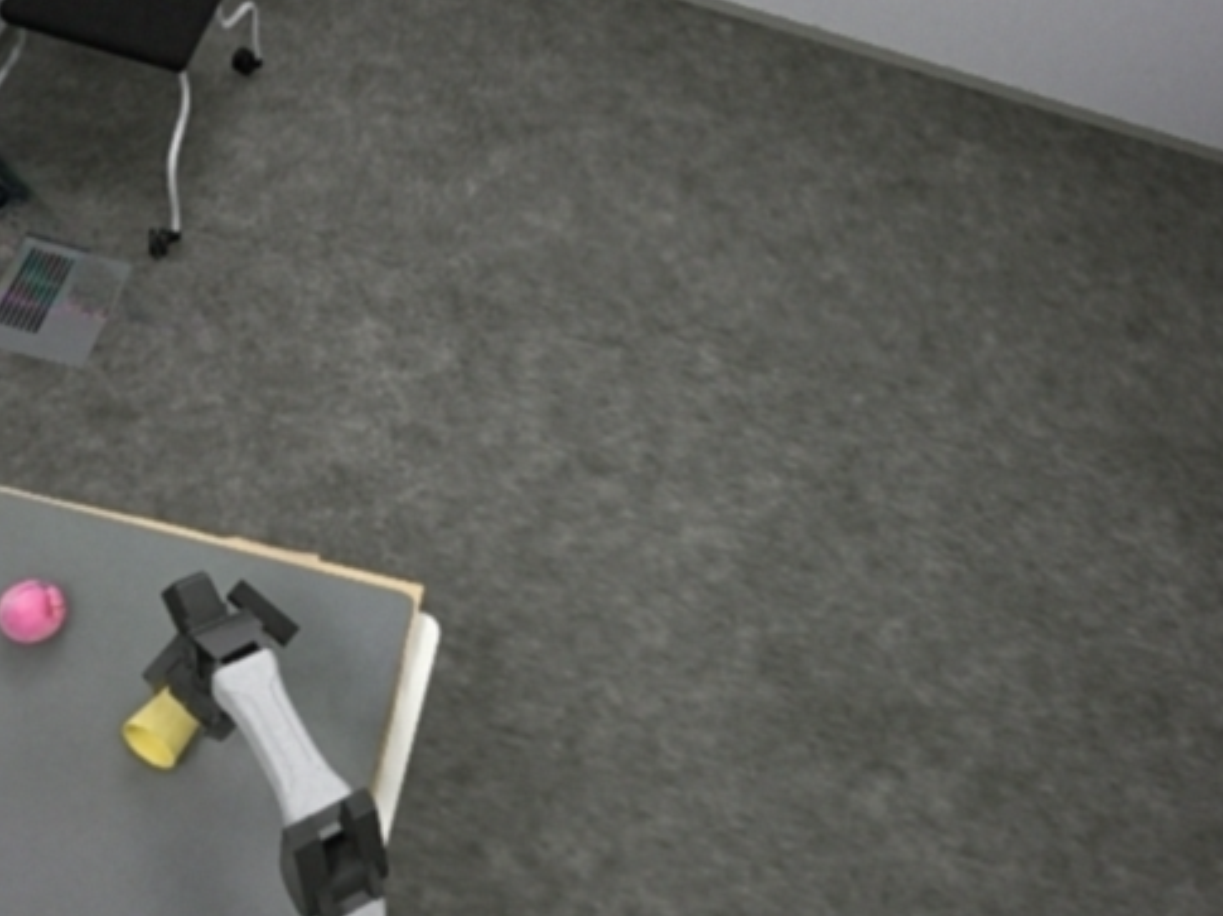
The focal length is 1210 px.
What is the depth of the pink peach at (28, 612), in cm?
143.0
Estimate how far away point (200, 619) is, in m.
1.294
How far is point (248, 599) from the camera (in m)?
1.408
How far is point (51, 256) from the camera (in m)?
2.859
